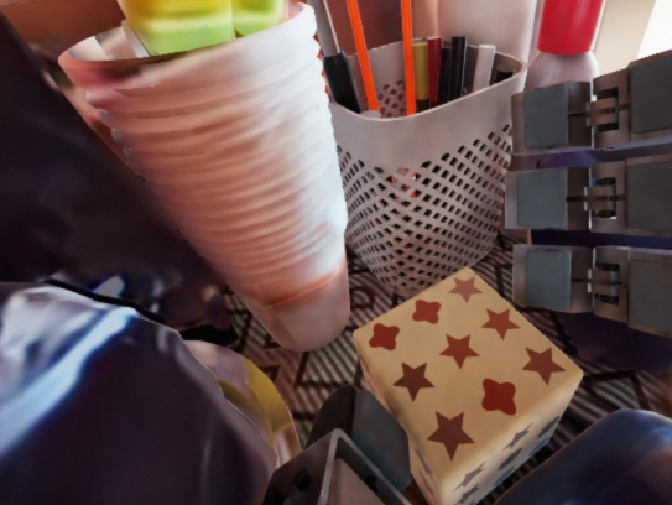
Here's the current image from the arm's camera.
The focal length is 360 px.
[request] Estimate how far from the lens the white pen located at (485, 73) is. Use millimeters. Digits only.
[reply] 166
[request] Estimate how far from the lens the light grey perforated basket located at (397, 150) is. Use millimeters. Digits only.
[reply] 139
[request] Estimate how far from the lens pixel (412, 404) is. Use millimeters. Digits only.
[reply] 113
[request] Estimate how far from the lens pixel (116, 499) is. Use millimeters. Digits only.
[reply] 99
[request] Estimate how far from the lens pixel (604, 270) is. Use millimeters. Digits only.
[reply] 125
[request] Estimate how far from the lens the patterned cube located at (423, 363) is. Use millimeters. Digits only.
[reply] 121
